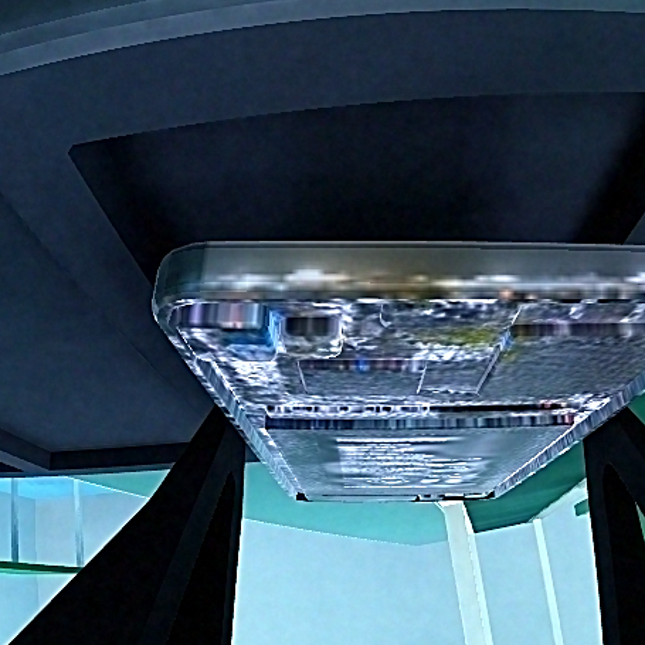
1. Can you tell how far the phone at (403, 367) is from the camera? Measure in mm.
~84 mm.
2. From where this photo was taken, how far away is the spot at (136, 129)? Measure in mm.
~65 mm.
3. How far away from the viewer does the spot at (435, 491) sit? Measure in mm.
~184 mm.
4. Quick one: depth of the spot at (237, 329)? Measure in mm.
~69 mm.
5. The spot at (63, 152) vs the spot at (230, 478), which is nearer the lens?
The spot at (63, 152).
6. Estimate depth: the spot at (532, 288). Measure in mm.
~63 mm.
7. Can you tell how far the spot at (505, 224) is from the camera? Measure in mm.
~106 mm.
